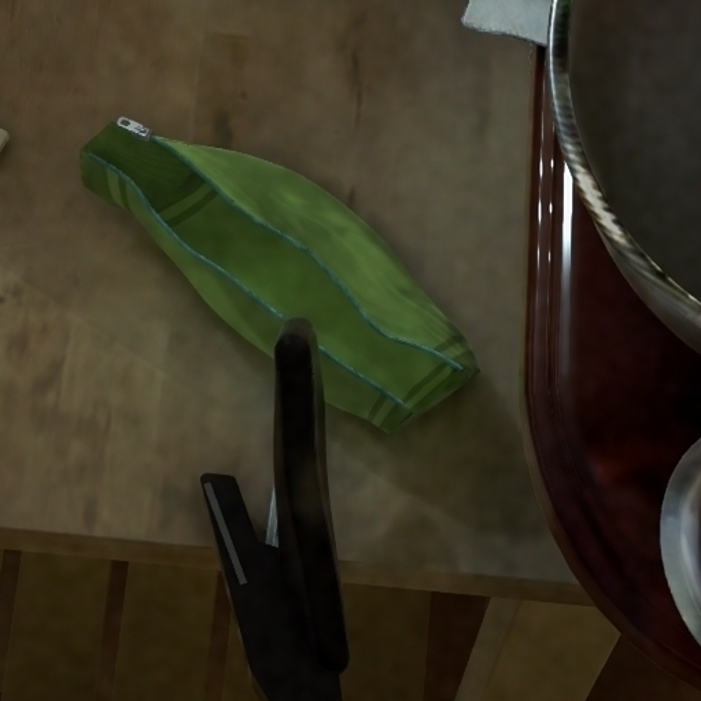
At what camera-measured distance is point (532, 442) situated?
1.046m

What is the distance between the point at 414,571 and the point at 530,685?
1.147 feet

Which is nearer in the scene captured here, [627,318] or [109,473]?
[627,318]

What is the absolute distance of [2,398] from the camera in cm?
119.3

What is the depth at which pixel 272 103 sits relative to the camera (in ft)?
4.127

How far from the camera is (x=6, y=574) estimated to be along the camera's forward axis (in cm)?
212.3

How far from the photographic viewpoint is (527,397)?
41.42 inches

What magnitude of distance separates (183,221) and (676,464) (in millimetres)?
306

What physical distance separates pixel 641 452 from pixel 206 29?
361 millimetres

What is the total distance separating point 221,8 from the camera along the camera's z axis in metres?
1.276

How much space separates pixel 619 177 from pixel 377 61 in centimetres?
25.7

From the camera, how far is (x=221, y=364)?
3.954 feet

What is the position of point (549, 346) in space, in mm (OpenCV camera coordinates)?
(81, -2, 1056)

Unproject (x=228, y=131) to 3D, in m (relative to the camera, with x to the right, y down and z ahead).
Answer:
(-0.059, -0.105, 1.251)

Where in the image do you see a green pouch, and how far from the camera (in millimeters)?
(236, 248), 1227 millimeters

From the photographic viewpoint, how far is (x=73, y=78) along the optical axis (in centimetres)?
125.7

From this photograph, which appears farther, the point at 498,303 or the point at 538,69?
the point at 498,303

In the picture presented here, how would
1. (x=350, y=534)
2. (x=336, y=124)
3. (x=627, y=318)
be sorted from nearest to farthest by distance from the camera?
(x=627, y=318)
(x=350, y=534)
(x=336, y=124)
